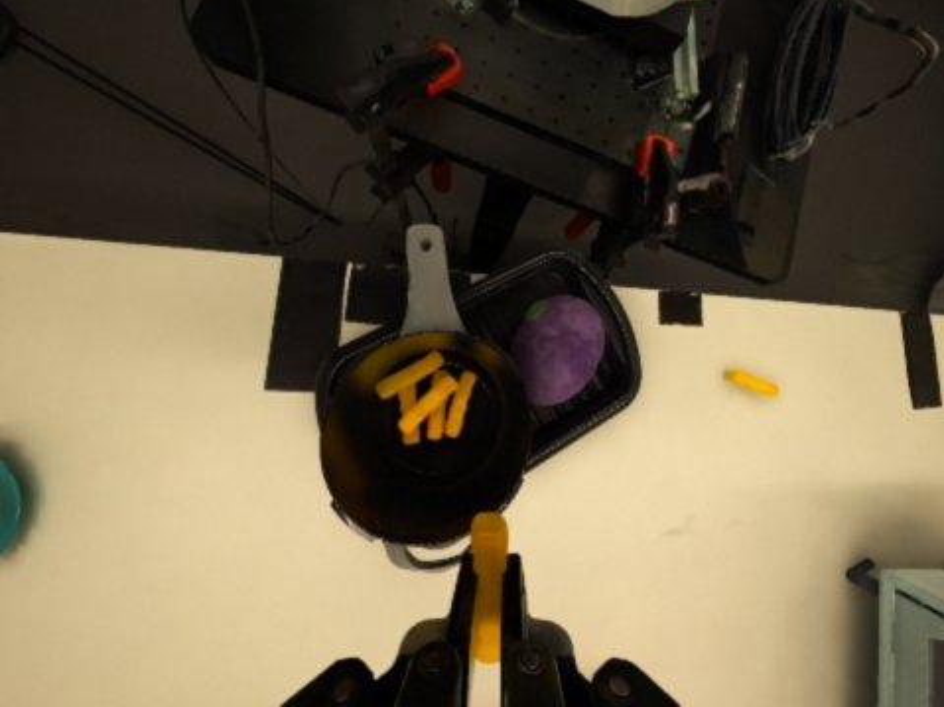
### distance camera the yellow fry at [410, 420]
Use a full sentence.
From the lens, the yellow fry at [410, 420] is about 22.0 cm away.

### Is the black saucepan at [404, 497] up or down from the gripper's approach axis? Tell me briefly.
Go down.

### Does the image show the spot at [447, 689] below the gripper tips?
Yes.

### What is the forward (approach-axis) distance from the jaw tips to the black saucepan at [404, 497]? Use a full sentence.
The axial distance from the jaws to the black saucepan is 8.9 cm.

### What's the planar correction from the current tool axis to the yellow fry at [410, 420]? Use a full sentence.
To line the gripper up with the yellow fry at [410, 420], it should move 6.4 cm left and 3.7 cm up.

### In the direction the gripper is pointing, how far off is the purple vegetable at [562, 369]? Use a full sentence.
In the gripper's forward direction, the gap from the tips to the purple vegetable at [562, 369] measures 8.7 cm.

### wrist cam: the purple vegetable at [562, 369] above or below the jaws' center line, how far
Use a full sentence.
Looking through the wrist camera, the vertical separation between the gripper's forward line and the purple vegetable at [562, 369] is 7.5 cm up.

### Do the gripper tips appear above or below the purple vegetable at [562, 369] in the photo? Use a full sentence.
In the photo, the gripper tips are below the purple vegetable at [562, 369].

